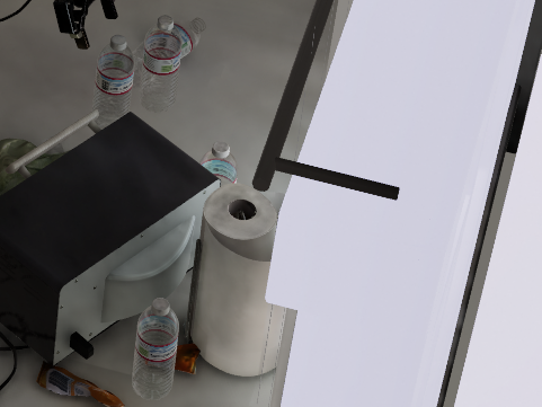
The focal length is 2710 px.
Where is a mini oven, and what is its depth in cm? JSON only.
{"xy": [126, 218], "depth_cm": 420.8}
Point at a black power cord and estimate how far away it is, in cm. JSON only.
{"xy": [3, 350], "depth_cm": 424.8}
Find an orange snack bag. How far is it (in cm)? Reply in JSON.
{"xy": [61, 386], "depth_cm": 420.0}
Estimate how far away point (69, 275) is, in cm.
411.0
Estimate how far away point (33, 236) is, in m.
4.16
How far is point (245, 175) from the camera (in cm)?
458.7
